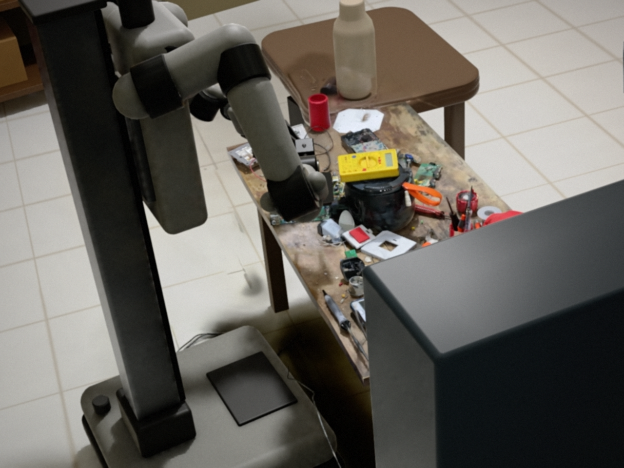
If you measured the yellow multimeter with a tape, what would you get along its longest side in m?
Around 0.13 m long.
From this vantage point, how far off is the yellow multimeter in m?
It's 2.34 m away.
